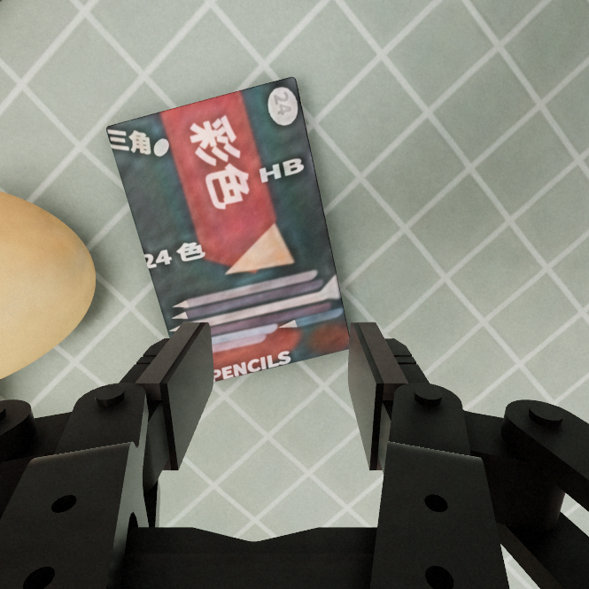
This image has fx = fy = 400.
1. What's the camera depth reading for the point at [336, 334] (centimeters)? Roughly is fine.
21
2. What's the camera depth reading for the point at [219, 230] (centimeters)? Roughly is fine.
20
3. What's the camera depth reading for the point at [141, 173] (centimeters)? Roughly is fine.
19
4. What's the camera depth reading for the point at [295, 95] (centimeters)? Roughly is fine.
19
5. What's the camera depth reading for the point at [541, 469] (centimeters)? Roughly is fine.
6
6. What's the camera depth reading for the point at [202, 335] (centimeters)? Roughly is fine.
11
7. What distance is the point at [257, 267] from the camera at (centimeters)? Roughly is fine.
20
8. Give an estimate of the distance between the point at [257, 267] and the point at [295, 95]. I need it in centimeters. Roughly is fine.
8
